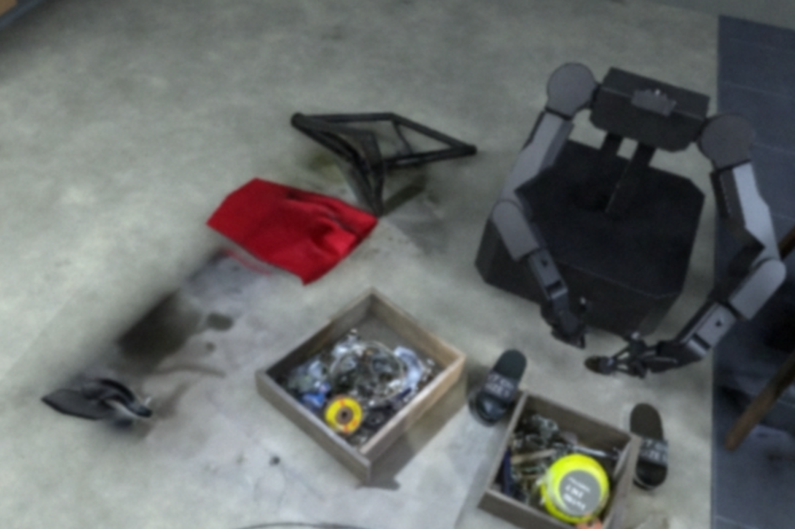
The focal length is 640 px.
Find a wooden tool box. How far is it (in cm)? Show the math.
Pixel: (490, 504)
Opposite edges: (499, 450), (626, 503)
Size in pixels = √((626 − 499)² + (503 − 450)²) = 138 px
Actual size ≈ 33.4 cm
Depth = focal length × actual size / size in pixels = 640 × 33.4 / 138 = 154.9 cm
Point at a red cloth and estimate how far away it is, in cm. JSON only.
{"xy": [272, 226], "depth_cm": 219.5}
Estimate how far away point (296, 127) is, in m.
2.585
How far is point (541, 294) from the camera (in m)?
1.805
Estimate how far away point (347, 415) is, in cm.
174.6
